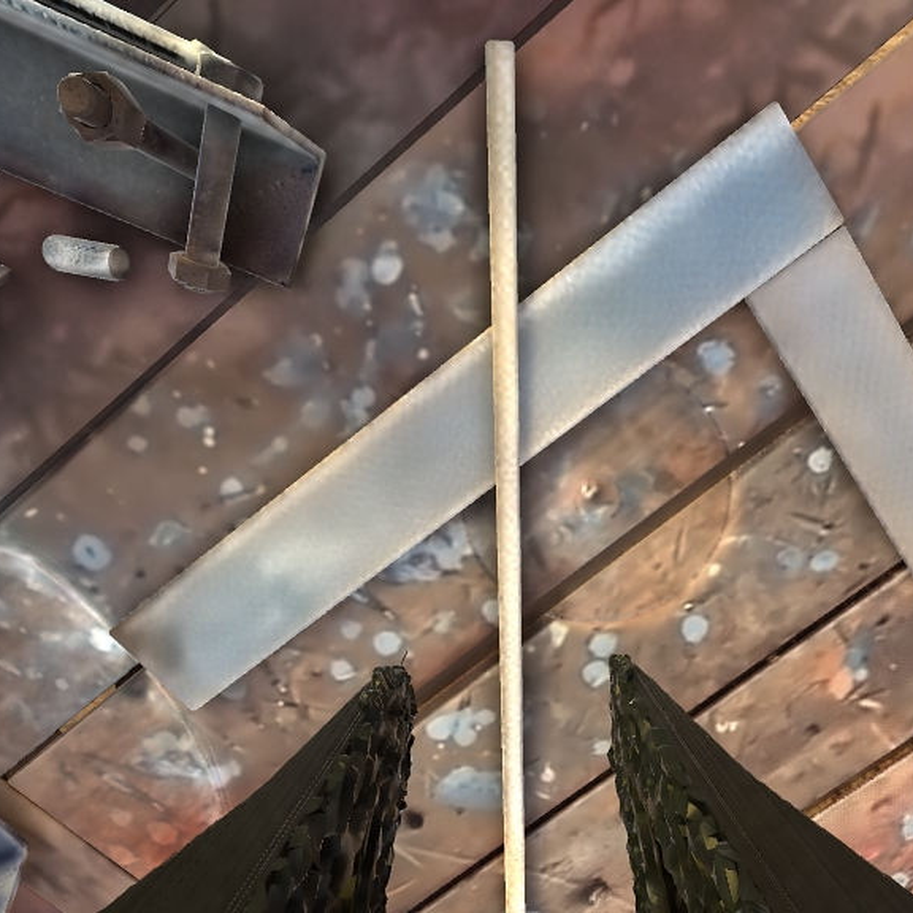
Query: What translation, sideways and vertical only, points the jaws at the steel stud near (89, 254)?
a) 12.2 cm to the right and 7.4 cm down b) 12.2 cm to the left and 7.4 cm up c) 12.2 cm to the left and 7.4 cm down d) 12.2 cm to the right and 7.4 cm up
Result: b
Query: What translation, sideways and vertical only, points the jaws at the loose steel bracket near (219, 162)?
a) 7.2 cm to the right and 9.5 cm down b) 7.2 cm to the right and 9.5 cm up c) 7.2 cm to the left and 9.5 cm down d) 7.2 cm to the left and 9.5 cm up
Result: d
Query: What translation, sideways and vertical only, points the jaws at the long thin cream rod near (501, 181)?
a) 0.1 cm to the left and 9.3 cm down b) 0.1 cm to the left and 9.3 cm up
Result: b
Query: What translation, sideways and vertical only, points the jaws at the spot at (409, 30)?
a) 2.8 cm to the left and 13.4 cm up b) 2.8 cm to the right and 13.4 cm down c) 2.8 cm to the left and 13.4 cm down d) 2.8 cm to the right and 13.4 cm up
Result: a
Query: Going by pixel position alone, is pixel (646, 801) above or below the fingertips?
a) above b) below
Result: b
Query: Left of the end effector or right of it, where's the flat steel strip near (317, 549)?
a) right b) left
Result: b
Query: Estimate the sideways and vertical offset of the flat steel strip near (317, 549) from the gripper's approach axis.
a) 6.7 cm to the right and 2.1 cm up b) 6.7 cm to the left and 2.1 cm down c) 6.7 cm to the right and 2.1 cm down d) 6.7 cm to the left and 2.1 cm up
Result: b
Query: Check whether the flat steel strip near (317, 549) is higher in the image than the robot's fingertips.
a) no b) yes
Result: b
